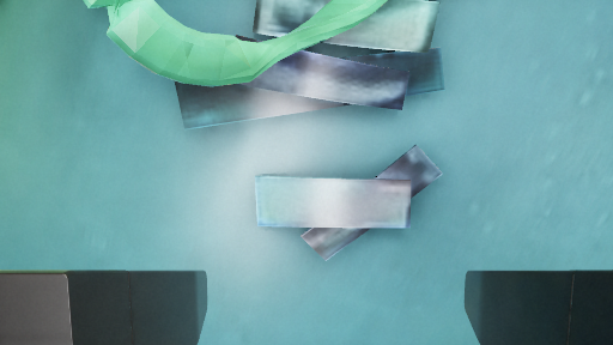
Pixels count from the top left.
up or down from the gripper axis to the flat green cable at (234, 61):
up
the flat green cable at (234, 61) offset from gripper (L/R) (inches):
1.1 to the left
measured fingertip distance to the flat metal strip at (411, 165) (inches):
2.9
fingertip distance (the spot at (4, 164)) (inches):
5.4
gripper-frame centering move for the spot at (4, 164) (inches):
4.6 to the left, then 0.8 up
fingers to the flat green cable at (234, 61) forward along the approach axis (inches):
0.7
